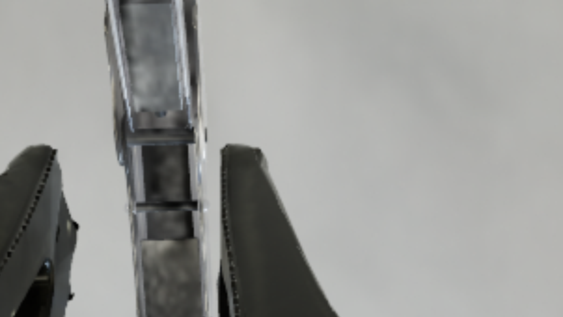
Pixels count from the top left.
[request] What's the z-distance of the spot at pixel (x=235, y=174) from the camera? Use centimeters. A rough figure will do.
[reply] It's roughly 10 centimeters from the lens.
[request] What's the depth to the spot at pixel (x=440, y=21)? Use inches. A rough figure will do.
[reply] 8 inches or so.
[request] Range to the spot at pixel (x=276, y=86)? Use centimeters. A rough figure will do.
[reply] Depth: 24 centimeters.
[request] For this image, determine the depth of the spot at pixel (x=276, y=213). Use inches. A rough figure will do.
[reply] I'd estimate 3 inches.
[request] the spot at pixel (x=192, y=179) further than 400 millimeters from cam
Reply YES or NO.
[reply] NO
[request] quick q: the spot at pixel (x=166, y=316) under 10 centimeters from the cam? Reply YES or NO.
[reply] NO
